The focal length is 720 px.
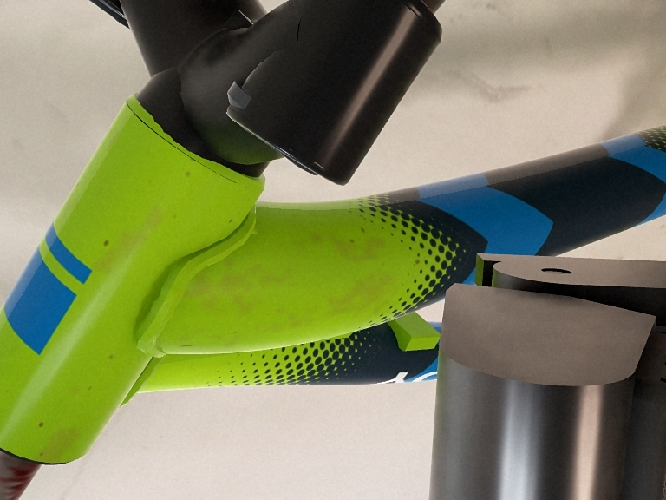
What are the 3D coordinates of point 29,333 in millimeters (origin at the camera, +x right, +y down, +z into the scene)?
(-91, 25, 214)

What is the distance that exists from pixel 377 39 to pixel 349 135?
0.069 ft

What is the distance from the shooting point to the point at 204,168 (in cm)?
20.3

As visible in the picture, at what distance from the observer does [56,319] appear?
212 millimetres

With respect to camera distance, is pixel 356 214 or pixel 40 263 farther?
pixel 356 214

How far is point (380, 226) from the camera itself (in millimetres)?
276

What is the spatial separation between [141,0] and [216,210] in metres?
0.066

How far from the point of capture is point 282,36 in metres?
0.158

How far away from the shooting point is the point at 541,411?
0.044m

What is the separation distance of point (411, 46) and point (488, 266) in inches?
3.49

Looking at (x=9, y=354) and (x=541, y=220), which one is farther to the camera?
(x=541, y=220)

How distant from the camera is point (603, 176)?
36.0 centimetres

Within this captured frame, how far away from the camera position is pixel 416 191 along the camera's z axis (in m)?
0.310

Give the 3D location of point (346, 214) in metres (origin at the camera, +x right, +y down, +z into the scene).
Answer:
(0.005, -0.013, 0.273)

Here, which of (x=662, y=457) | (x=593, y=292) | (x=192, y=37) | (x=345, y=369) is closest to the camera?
(x=662, y=457)

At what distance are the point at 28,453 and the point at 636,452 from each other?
21.6cm

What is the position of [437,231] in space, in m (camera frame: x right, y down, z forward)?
(0.042, -0.007, 0.291)

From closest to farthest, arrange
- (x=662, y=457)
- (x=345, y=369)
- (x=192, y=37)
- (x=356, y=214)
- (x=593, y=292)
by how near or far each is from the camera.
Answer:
(x=662, y=457)
(x=593, y=292)
(x=192, y=37)
(x=356, y=214)
(x=345, y=369)

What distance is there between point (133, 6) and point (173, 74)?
1.14 inches

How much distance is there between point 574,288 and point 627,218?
319 millimetres

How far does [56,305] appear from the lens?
21.2 cm

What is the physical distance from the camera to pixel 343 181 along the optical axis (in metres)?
0.167
